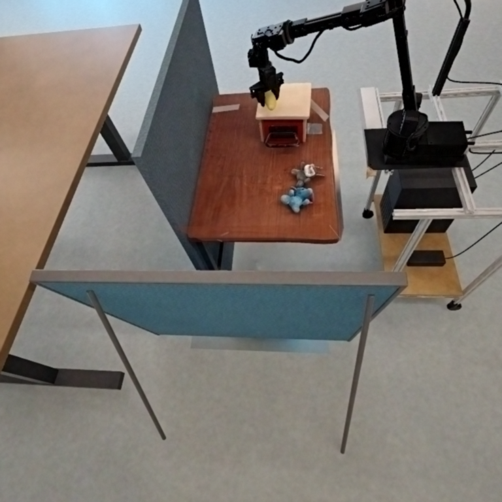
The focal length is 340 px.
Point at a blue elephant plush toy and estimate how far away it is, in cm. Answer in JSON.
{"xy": [300, 193], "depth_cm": 88.5}
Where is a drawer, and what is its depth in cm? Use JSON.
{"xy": [285, 134], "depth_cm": 98.4}
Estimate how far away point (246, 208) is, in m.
0.922
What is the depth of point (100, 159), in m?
2.112
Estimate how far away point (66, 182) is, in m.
1.042
